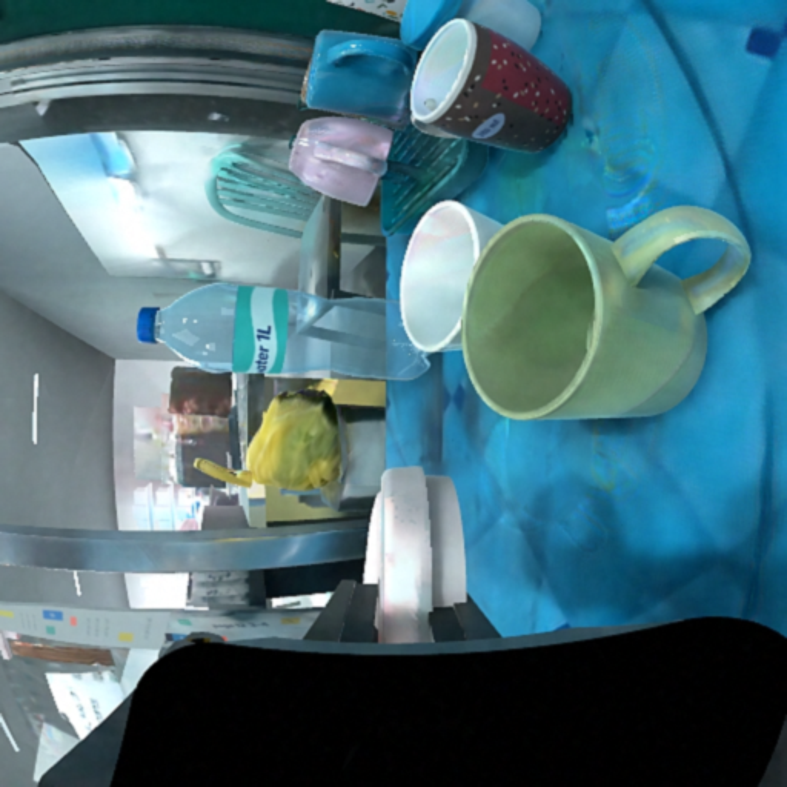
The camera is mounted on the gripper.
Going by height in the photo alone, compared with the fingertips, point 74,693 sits lower.
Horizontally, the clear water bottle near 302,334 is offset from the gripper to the left.
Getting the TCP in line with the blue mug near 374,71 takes 1.8 cm to the left and 35.6 cm up.
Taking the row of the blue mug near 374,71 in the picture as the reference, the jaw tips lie below it.
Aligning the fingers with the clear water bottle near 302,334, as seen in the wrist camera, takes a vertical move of 14.7 cm up.
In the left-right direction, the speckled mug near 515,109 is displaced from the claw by 7.4 cm to the right.
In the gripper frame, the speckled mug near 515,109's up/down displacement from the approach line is 25.9 cm up.
